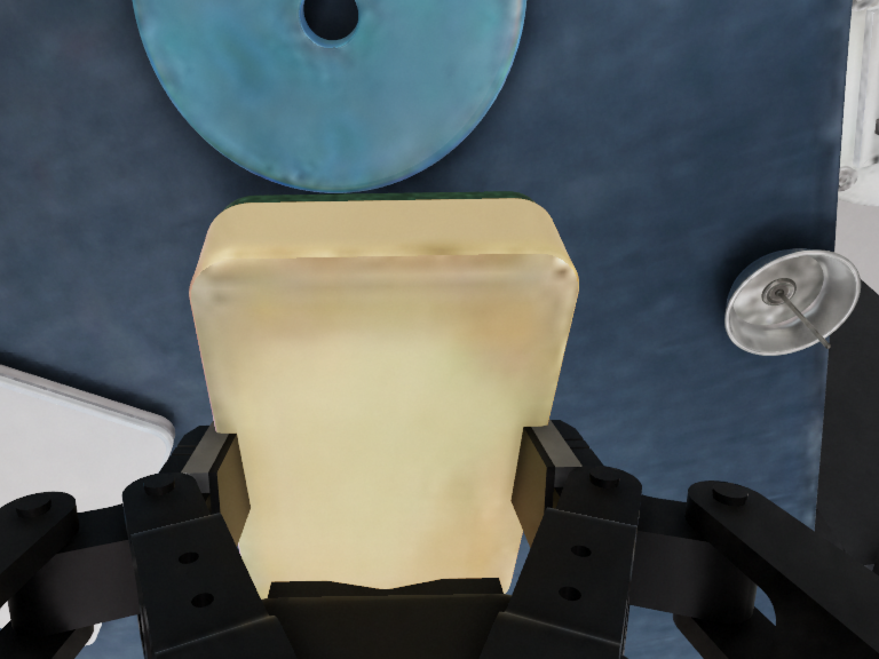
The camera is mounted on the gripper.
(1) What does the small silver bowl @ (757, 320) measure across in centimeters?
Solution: 4.8cm
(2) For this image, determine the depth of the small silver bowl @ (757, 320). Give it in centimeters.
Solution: 25.5cm
